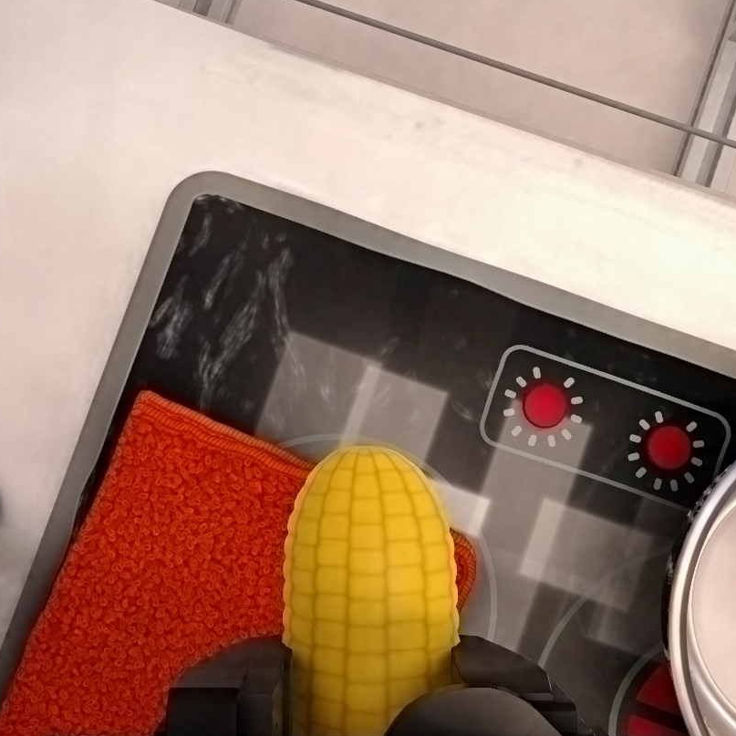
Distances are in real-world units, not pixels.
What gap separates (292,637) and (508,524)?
0.104 meters

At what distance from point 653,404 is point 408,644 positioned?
0.427ft

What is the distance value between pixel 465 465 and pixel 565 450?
0.028 metres

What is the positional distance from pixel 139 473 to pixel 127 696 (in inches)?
2.33

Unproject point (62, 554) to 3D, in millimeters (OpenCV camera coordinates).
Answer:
(-84, 51, 243)

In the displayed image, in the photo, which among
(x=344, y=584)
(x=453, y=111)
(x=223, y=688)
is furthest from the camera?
(x=453, y=111)

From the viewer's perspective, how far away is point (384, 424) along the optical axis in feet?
0.811

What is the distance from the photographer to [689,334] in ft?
0.835

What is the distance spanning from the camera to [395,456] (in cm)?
15.7

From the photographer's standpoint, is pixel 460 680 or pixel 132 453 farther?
pixel 132 453

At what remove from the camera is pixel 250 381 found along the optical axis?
0.247 metres

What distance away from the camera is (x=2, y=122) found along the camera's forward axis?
25.5 centimetres

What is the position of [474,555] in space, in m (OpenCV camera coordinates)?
(0.029, 0.051, 0.241)

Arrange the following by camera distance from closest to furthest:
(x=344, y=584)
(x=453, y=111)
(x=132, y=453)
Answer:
1. (x=344, y=584)
2. (x=132, y=453)
3. (x=453, y=111)

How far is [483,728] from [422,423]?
0.440 ft

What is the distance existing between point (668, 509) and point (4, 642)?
7.38 inches

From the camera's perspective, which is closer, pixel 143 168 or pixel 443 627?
pixel 443 627

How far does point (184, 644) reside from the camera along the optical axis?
23.5 cm

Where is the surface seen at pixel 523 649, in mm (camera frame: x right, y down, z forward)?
(43, 77, 243)

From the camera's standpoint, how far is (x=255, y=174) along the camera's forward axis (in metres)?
0.256

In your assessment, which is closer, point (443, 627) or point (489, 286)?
point (443, 627)

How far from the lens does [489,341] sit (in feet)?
0.818

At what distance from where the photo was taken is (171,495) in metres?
0.237
